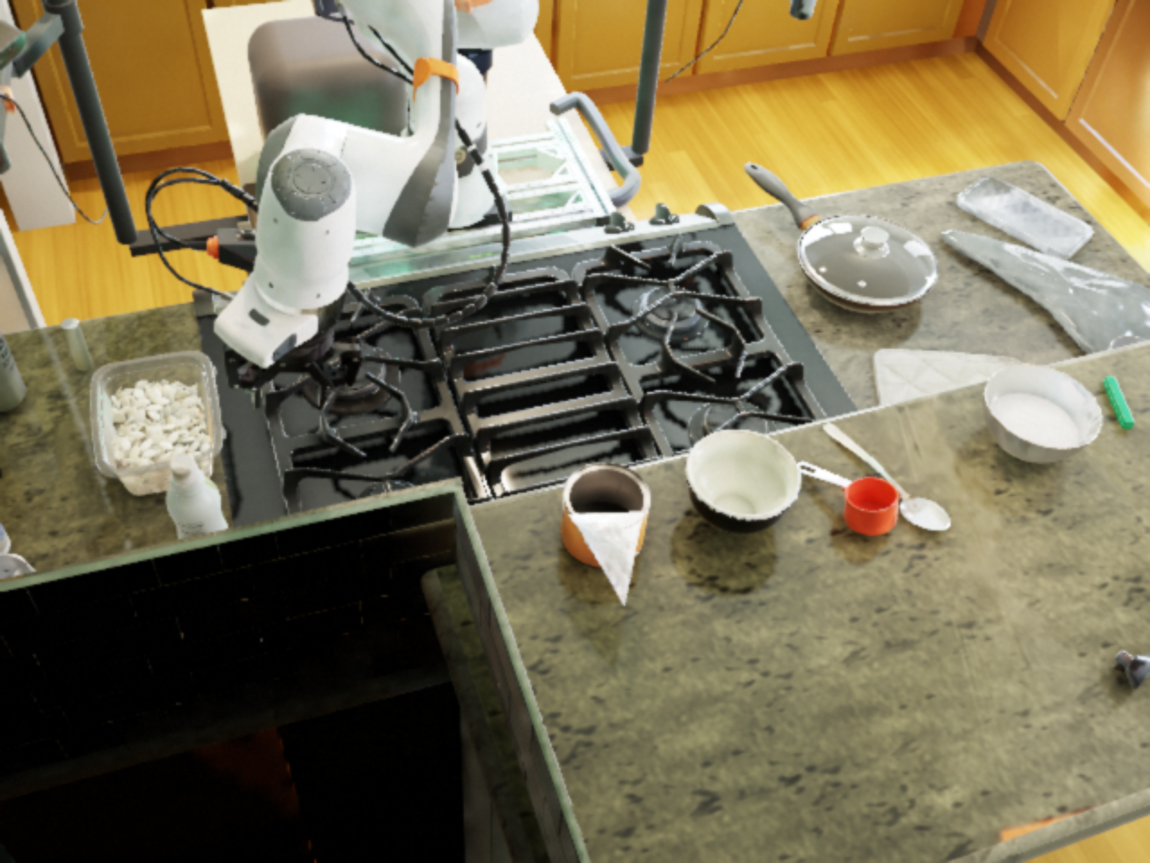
The mixing bowl at (1025, 401) width? Measure in m.
0.13 metres
the mixing bowl at (1025, 401) vs the glass pan lid at (895, 266), which is further away
The glass pan lid
Please determine how far apart the stove grate at (514, 382) and the glass pan lid at (895, 266) are. Measure in m.
0.58 metres
